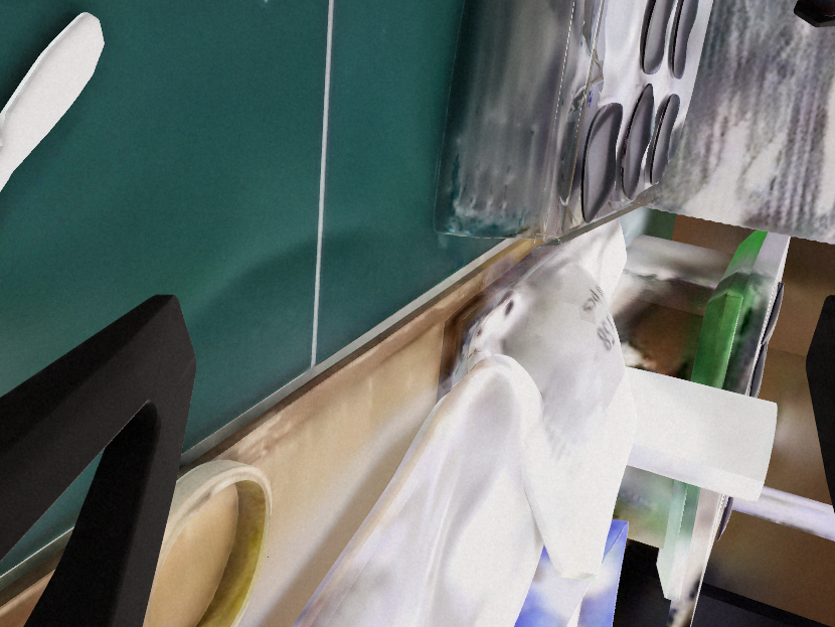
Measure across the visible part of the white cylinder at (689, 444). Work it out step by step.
Real span: about 10.0 cm
Endpoints: (681, 481), (704, 385)
Span in the image = sqrt((704 - 681)^2 + (481 - 385)^2) = 99 px
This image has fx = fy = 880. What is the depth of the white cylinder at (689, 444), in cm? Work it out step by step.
Depth = focal length * real span / span in the image = 880 * 10.0 / 99 = 88.9 cm
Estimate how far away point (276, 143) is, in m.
0.378
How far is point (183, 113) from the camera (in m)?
0.320
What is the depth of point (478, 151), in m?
0.533
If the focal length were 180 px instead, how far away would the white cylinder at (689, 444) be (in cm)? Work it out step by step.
Depth = focal length * real span / span in the image = 180 * 10.0 / 99 = 18.2 cm
